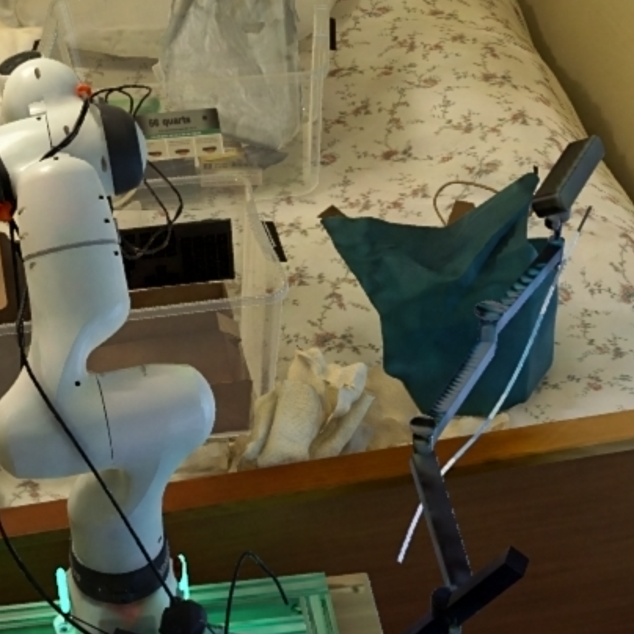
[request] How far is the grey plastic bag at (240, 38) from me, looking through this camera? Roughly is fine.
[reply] Somewhere near 3.0 metres.
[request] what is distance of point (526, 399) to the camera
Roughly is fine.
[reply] Close to 2.5 metres.
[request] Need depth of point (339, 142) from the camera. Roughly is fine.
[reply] About 3.1 metres.
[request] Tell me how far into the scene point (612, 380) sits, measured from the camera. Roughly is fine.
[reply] I'd estimate 2.5 metres.
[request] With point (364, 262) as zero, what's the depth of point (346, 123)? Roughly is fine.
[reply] 0.8 metres behind.
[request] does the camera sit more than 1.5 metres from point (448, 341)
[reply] Yes
